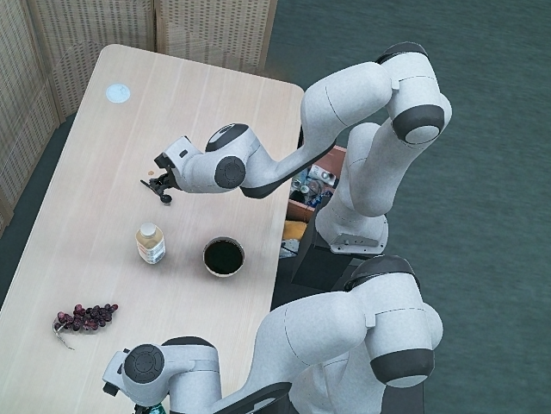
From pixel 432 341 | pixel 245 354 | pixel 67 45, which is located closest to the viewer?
pixel 432 341

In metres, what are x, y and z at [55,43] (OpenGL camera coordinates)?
(-0.823, 0.611, -2.275)

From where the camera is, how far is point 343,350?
0.959 metres

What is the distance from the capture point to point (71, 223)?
172.6 cm

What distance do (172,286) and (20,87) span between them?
103.1 cm

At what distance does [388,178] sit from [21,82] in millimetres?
1445

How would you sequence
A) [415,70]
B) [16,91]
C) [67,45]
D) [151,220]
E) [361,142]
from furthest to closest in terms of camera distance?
[67,45] > [16,91] > [151,220] > [361,142] > [415,70]

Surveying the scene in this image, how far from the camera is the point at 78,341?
158.2cm

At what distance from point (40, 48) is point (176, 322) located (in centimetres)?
123.5

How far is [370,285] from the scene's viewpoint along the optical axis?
0.996 m

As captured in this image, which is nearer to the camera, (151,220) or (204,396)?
(204,396)

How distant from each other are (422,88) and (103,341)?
1.022 metres

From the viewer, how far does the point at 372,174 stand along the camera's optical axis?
1.444m

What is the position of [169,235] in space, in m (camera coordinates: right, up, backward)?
(-0.307, -0.081, -1.756)

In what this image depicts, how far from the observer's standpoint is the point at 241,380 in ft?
5.253

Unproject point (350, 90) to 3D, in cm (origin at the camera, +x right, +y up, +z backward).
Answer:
(14.6, 22.5, -117.5)

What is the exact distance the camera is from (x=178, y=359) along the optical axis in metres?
1.092

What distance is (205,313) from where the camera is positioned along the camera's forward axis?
1668 millimetres

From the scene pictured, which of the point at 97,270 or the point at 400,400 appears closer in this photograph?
the point at 97,270

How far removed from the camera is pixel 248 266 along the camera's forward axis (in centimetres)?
175.0

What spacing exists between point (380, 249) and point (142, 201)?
2.364 feet

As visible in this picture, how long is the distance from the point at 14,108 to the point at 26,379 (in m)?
1.071

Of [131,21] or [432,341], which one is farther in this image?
[131,21]
